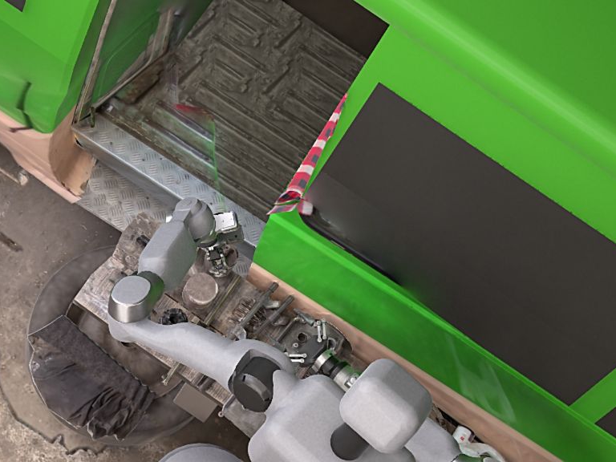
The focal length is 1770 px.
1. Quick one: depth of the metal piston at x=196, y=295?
Estimated at 14.1 feet.
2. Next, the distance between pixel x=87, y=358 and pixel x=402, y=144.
Straight line: 4.4 feet.
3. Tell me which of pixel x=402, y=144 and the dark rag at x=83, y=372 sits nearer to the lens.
The nearer one is pixel x=402, y=144.
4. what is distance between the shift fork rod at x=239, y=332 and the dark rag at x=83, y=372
The distance is about 1.7 feet.
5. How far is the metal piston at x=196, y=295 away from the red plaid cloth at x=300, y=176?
They're about 1.9 feet apart.
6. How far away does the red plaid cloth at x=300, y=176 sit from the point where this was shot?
12.7 feet.
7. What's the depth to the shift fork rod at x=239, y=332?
It's roughly 14.2 feet from the lens.
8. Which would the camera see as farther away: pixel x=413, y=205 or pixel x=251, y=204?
It's pixel x=251, y=204.
